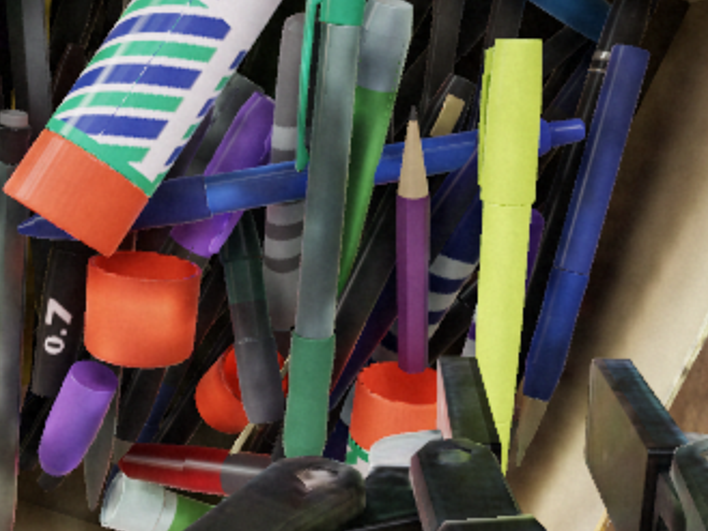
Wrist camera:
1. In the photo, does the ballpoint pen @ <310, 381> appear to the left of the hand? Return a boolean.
True
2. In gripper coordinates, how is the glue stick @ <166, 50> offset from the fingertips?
Left by 7.3 centimeters, up by 6.2 centimeters, forward by 4.4 centimeters.
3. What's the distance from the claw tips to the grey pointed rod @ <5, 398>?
~14.0 centimeters.
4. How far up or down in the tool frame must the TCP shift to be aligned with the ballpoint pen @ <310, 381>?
Down by 1.5 centimeters.
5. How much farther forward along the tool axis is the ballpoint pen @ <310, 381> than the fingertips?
~4.9 centimeters.
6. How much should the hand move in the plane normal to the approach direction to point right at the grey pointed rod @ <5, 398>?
Left by 12.4 centimeters, down by 2.5 centimeters.
